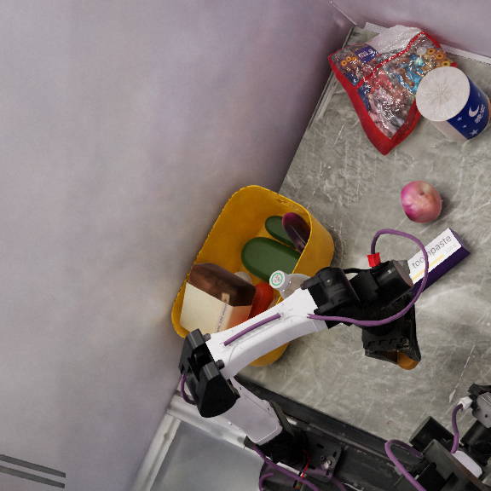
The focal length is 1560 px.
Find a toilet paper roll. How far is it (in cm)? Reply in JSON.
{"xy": [447, 99], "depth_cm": 277.9}
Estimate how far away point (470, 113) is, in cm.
278.8
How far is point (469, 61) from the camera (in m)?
2.908
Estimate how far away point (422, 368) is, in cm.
275.6
